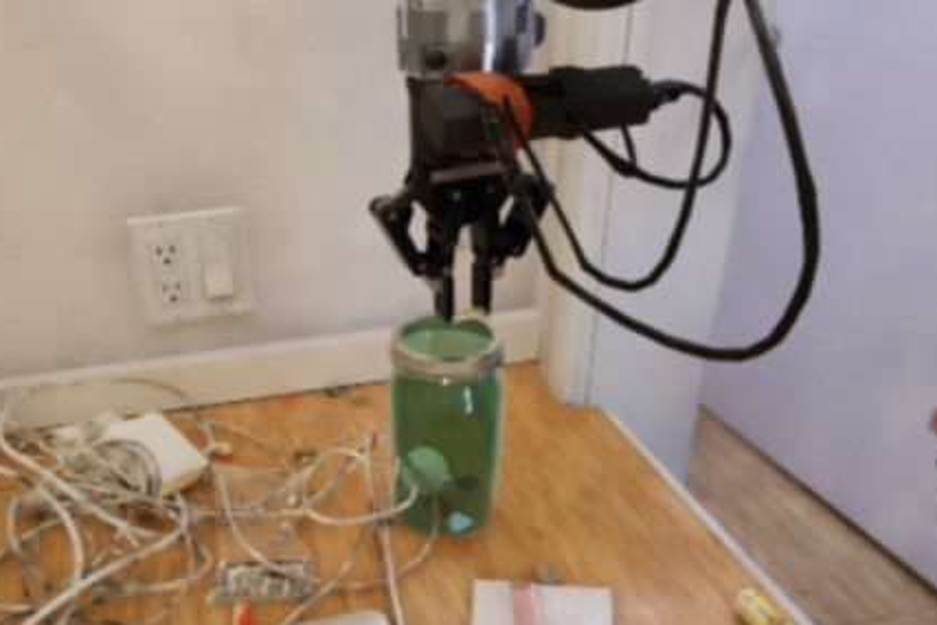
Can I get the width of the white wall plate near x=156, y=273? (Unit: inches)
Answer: 4.3
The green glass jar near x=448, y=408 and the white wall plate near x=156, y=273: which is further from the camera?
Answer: white wall plate
